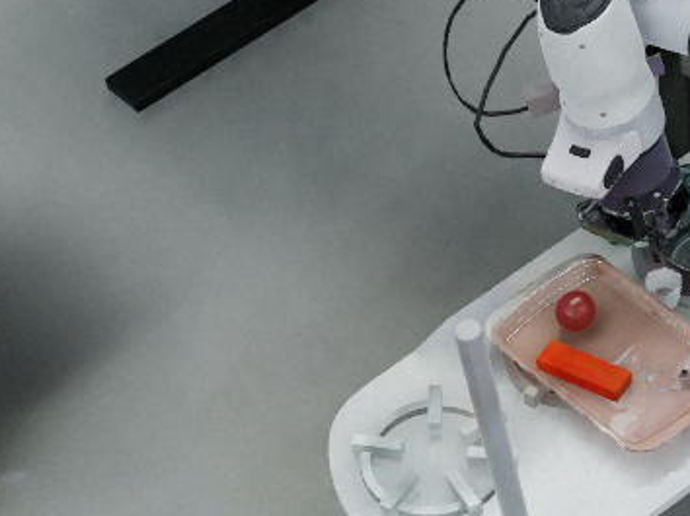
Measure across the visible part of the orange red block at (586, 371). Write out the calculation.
True span: about 9.0 cm
Endpoints: (541, 352), (627, 388)
Apparent span = sqrt((627 - 541)^2 + (388 - 352)^2) = 93 px
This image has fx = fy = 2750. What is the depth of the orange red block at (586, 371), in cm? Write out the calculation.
Depth = focal length * true span / apparent span = 2750 * 9.0 / 93 = 266.1 cm
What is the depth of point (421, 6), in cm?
368.3
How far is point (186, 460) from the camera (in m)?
3.200
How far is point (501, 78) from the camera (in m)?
3.577
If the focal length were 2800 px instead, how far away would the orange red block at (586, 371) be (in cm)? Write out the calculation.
Depth = focal length * true span / apparent span = 2800 * 9.0 / 93 = 271.0 cm
